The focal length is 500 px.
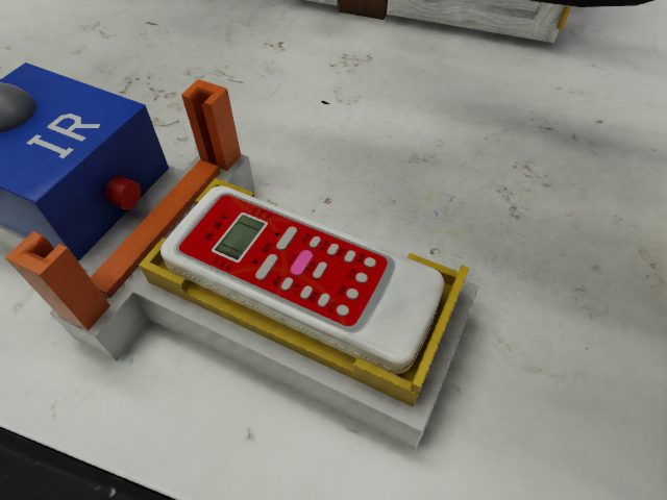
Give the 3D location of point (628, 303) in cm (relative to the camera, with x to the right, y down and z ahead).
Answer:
(17.0, 3.1, 28.6)

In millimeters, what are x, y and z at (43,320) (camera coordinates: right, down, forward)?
(-164, 40, 281)

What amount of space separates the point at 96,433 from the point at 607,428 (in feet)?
0.825

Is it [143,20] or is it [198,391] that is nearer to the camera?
[198,391]

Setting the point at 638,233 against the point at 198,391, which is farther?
the point at 638,233

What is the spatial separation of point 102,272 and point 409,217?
0.607 ft

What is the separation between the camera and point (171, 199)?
0.287 m

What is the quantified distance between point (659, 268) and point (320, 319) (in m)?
0.219

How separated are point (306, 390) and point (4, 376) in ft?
0.529

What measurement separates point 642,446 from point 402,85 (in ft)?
0.978

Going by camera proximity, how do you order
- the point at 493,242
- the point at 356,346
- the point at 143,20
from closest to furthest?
the point at 356,346
the point at 493,242
the point at 143,20

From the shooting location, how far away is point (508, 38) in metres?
0.447

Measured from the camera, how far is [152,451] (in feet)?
0.785

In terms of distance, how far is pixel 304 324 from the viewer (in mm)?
222

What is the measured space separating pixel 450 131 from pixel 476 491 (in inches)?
9.76

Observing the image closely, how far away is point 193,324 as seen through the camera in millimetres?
250

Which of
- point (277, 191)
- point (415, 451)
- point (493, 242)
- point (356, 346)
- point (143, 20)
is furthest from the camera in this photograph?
point (143, 20)

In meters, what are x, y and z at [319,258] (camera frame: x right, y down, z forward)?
(-0.007, 0.004, 0.239)

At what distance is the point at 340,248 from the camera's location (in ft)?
0.796

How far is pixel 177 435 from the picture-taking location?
0.244m

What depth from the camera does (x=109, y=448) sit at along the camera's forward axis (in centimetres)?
24.0

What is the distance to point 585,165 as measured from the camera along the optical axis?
0.352 m

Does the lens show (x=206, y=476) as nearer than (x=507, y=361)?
Yes
